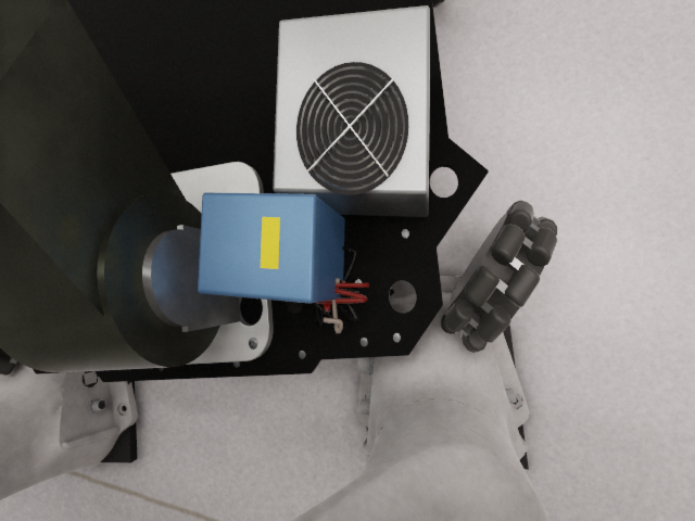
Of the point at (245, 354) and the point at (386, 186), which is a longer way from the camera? It would be the point at (245, 354).
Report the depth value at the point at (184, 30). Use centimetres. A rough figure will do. Estimated at 39cm.
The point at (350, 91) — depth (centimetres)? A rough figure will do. It's about 25cm away.
